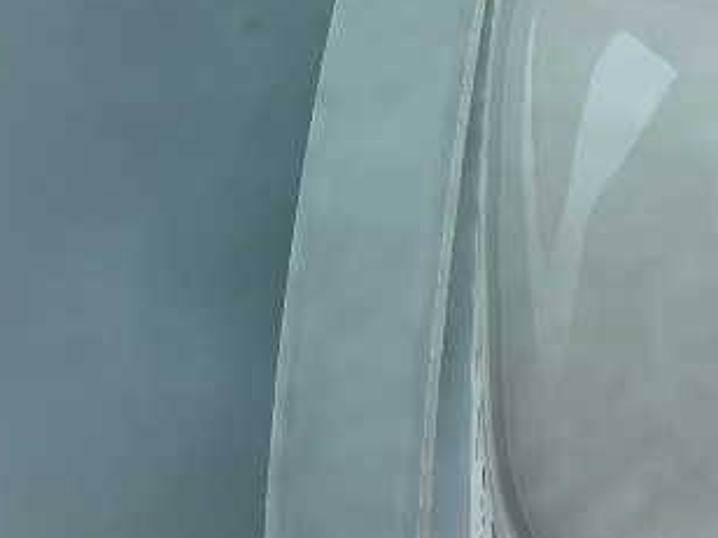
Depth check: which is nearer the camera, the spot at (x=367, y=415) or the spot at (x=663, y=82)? spot at (x=367, y=415)
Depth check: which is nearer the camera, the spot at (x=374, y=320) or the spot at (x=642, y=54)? spot at (x=374, y=320)
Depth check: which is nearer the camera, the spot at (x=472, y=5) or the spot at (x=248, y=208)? spot at (x=472, y=5)
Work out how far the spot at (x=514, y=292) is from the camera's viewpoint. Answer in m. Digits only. 0.240
